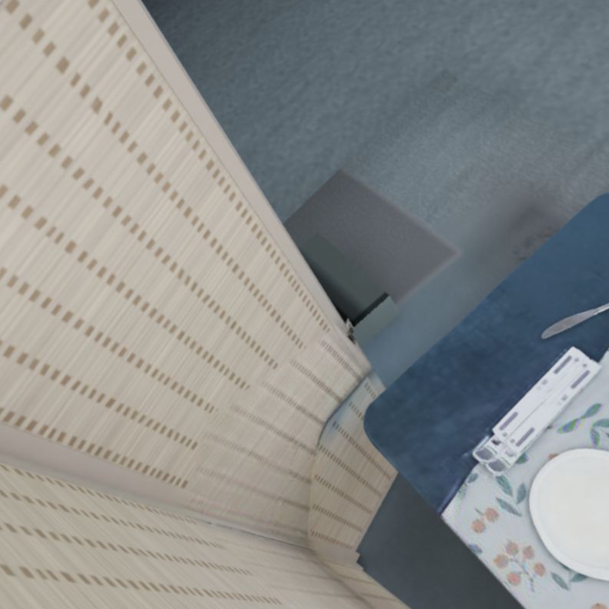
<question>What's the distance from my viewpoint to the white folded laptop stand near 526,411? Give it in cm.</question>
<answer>Approx. 118.8 cm.</answer>
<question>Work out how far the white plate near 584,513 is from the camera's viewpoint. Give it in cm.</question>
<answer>Approx. 109.8 cm.</answer>
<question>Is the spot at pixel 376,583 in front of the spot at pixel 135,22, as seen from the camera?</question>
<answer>No.</answer>
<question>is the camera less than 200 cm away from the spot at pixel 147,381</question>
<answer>Yes.</answer>
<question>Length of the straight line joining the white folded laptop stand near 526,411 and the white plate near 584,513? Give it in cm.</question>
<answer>Approx. 19.1 cm.</answer>
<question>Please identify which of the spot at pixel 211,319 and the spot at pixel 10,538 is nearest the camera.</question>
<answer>The spot at pixel 10,538.</answer>
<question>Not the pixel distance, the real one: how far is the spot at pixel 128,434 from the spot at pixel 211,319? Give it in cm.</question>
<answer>Approx. 20.9 cm.</answer>
